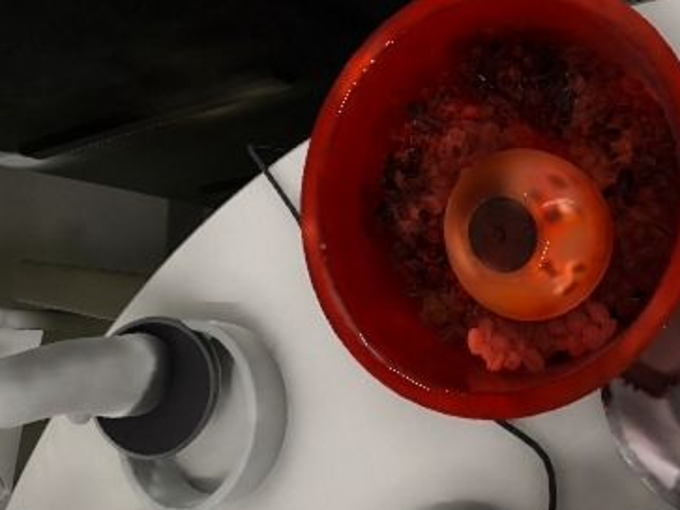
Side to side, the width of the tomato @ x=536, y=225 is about 2.4 inches.
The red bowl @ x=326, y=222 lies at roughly 14.0 inches from the camera.
